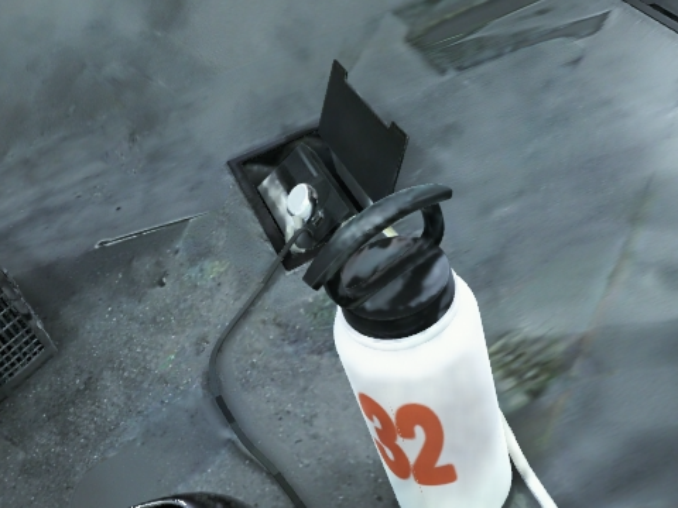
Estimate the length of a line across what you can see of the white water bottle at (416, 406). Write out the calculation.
Physical size ≈ 8.7 cm
Edges: (365, 422), (494, 383)
Size in the image = √((494 - 365)² + (422 - 383)²) = 135 px
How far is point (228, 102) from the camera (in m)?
1.105
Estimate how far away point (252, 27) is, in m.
1.247
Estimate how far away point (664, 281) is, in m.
0.751
